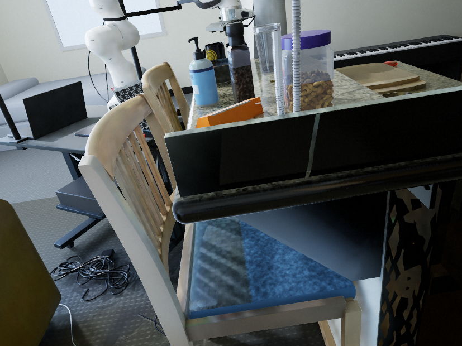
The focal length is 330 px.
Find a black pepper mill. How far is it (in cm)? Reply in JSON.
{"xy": [242, 66], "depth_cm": 88.7}
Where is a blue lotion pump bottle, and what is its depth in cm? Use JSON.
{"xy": [201, 94], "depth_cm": 92.5}
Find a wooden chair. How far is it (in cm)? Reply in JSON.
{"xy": [214, 290], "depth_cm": 79.3}
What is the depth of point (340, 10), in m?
2.673
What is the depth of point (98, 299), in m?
1.675
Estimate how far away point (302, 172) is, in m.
0.516
